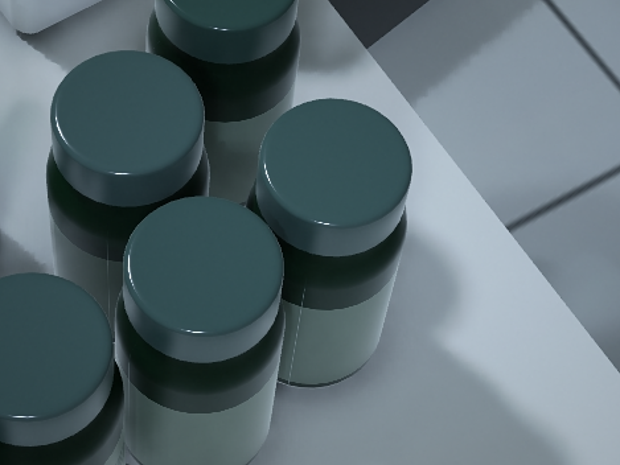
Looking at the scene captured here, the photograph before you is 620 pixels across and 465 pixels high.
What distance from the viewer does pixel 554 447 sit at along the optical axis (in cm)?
57.8

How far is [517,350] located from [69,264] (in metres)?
0.154

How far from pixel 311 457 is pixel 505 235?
109mm

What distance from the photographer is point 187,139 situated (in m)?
0.503

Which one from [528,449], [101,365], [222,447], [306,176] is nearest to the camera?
[101,365]

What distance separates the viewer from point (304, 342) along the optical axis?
1.804ft

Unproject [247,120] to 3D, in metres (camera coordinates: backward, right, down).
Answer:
(-0.563, -0.020, -0.035)

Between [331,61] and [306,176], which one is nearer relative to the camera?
[306,176]

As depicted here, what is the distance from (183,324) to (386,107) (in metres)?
0.190

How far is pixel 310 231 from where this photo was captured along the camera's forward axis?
498 mm

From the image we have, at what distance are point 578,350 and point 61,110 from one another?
0.655 ft

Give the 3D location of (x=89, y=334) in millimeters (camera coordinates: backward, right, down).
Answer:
(-470, -58, 27)

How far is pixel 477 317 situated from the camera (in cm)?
60.0

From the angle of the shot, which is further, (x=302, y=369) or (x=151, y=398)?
(x=302, y=369)

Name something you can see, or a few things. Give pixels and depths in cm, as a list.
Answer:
- green stock bottle (189, 374): 49.4 cm

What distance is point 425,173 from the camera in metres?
0.627

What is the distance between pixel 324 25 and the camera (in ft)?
2.152

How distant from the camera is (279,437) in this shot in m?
0.572
